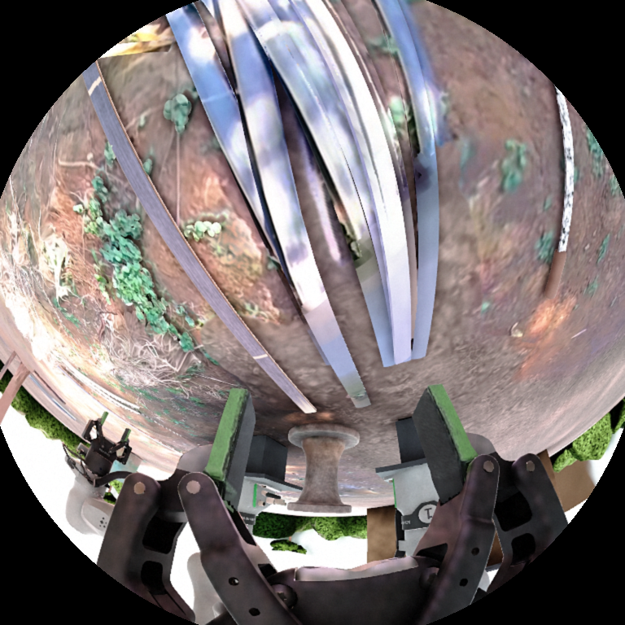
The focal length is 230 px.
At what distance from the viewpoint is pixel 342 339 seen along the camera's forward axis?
295 mm

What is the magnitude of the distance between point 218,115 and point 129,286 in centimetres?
26.9

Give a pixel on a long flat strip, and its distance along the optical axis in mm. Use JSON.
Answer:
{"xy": [156, 203], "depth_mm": 190}

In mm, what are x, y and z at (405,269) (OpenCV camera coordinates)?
(99, -45, 227)

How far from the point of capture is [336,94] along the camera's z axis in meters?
0.125

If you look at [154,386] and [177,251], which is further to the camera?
[154,386]

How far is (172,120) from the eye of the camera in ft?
0.445

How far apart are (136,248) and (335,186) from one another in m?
0.253

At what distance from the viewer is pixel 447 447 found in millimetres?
61

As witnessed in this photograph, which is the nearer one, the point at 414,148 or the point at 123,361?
the point at 414,148

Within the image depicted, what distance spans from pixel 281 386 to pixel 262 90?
0.414 meters

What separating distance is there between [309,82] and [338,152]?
7.0cm

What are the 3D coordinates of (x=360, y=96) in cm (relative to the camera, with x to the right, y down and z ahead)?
(3.9, -17.2, 12.2)

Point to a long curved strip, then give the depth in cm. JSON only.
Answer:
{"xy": [286, 232], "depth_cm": 19.8}

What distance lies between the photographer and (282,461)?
0.644 metres

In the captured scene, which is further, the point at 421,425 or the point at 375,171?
the point at 375,171

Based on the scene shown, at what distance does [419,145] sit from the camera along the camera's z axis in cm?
15.4

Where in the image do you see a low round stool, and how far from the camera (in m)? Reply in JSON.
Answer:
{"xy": [311, 438], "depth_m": 0.550}

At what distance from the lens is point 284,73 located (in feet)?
0.366

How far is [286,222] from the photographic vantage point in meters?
0.192
